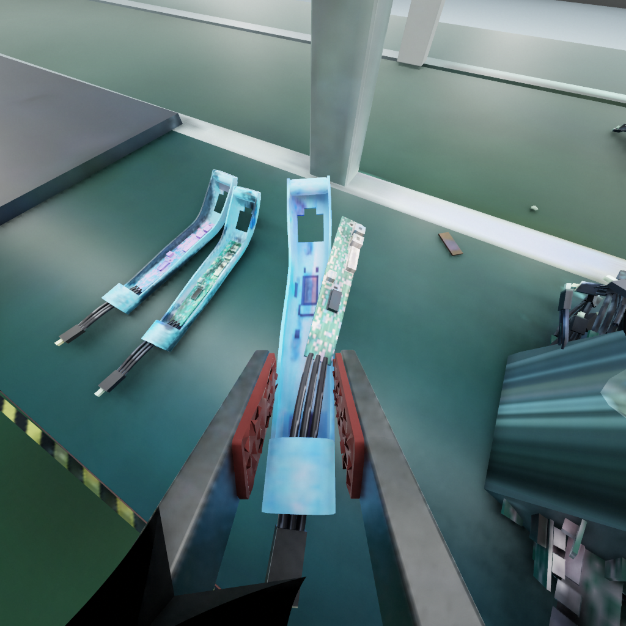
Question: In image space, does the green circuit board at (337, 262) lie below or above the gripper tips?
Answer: The green circuit board at (337, 262) appears above the gripper tips in the photo.

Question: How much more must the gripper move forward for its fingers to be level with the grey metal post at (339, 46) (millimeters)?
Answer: About 157 millimeters, forward only.

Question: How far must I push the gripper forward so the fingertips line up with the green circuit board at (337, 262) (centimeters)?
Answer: Approximately 4 centimeters.

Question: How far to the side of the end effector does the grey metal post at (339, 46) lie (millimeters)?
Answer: Looks like 25 millimeters to the right.

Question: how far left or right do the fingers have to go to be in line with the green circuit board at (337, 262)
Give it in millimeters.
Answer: Roughly 16 millimeters to the right.

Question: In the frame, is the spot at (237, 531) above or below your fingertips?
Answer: In the frame, the spot at (237, 531) is below the fingertips.

